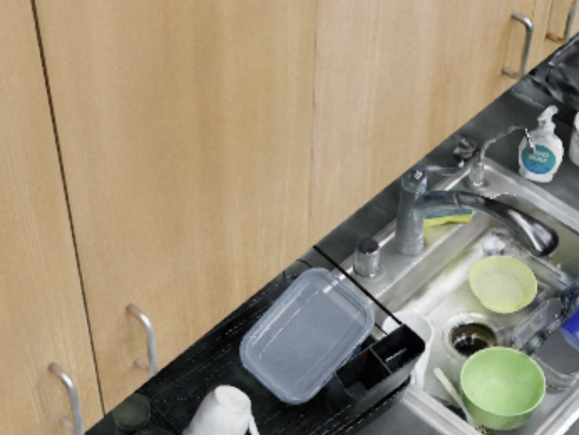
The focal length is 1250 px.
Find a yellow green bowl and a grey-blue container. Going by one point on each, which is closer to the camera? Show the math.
Yellow green bowl: at (501, 273), depth ~ 237.0 cm
Grey-blue container: at (330, 337), depth ~ 196.1 cm
Compare the depths: 196.1 < 237.0
Closer to the camera: grey-blue container
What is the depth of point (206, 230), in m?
1.37
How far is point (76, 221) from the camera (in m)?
1.18
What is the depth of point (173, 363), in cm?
203.8
